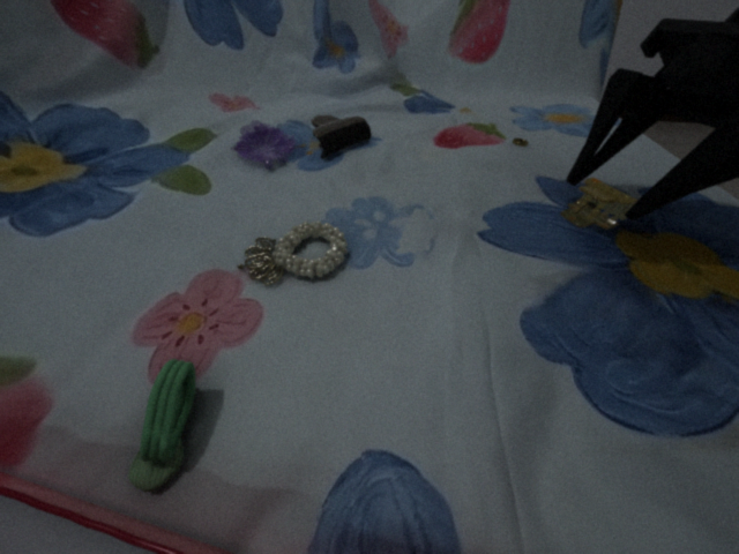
Operator: Between the purple hair tie at column 267, row 146 and the spot at pixel column 0, row 446, which is further from where the shot was taken?
Robot: The purple hair tie at column 267, row 146
Operator: How far from the camera would you say the green hair tie at column 170, row 399 is?
Robot: 11.3 cm
Operator: How much distance separates the camera from the white pearl hair tie at column 284, row 256?
Robot: 19.6 cm
Operator: Which of the spot at pixel column 465, row 309 and the spot at pixel column 403, row 57 is at the front, depth-wise?
Robot: The spot at pixel column 465, row 309
Operator: So how far away from us is the spot at pixel column 166, row 328 in this picture?
Robot: 16.4 cm
Operator: Need depth of the spot at pixel column 589, row 516 from the camera.
Robot: 10.3 cm
